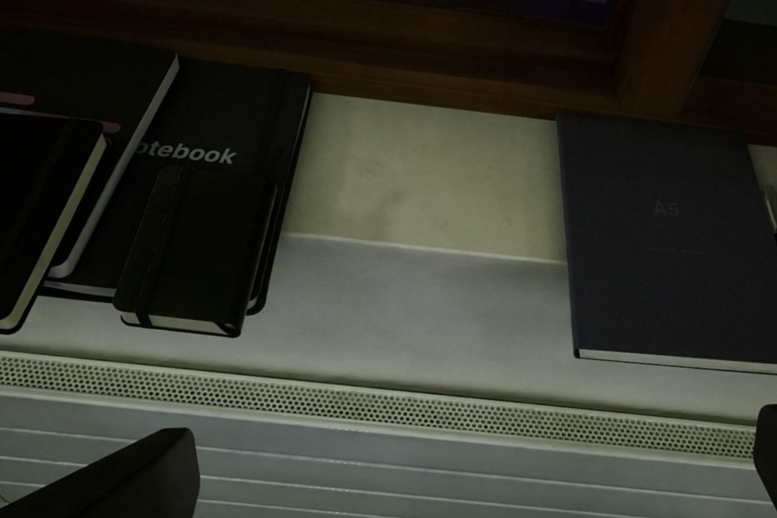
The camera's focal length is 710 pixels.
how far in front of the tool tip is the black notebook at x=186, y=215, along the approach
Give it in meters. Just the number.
0.321
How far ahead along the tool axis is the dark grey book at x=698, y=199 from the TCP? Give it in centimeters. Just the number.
38.7
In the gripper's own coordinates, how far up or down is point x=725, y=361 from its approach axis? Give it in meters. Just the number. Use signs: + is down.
0.106
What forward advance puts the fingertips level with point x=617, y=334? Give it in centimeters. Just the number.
29.5
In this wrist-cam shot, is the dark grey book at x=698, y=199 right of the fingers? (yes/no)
Yes.
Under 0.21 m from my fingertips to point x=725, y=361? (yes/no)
No.
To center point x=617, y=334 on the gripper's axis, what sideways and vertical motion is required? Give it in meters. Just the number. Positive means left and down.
(-0.114, 0.091)
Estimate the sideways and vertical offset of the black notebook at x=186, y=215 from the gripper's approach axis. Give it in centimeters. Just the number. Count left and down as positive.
(13.7, 2.3)
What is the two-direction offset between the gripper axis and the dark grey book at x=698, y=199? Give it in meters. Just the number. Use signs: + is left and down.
(-0.191, 0.027)
